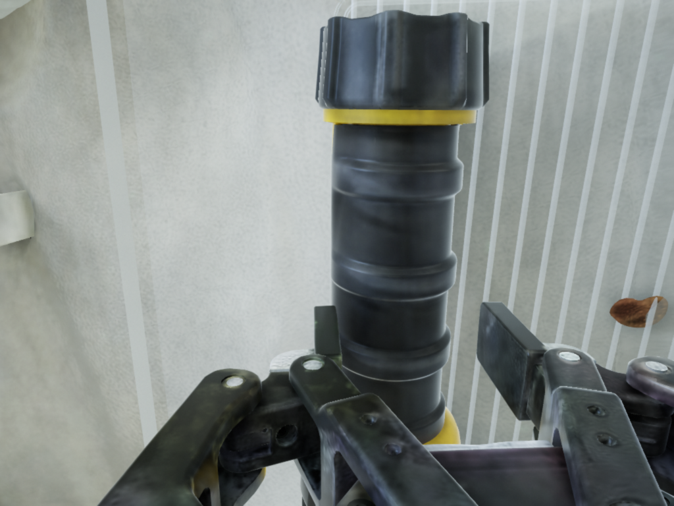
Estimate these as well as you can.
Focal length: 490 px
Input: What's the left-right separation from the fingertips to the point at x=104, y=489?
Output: 16.0 cm left.
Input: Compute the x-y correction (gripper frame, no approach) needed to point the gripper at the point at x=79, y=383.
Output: 16.5 cm left, then 7.8 cm down.
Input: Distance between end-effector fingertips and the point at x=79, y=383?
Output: 20.8 cm.
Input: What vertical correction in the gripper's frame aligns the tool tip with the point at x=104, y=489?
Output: 15.1 cm down.
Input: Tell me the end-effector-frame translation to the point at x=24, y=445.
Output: 20.3 cm left, then 12.0 cm down, then 10.4 cm forward.
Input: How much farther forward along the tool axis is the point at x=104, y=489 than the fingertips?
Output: 10.1 cm.
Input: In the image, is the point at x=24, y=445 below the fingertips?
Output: Yes.
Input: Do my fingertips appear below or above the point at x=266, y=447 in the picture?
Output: Above.
